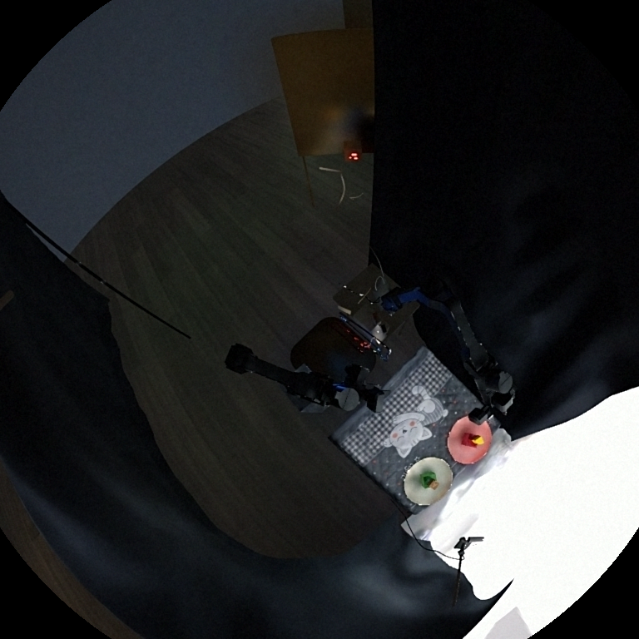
Looking through the camera, the white plate located at column 409, row 487 is about 32 inches away.
Between the white plate located at column 409, row 487 and pixel column 428, row 443, the distance is 7 inches.
When pixel column 319, row 335 and pixel column 408, row 396 are compared by distance to the camera, the closer is pixel column 408, row 396.
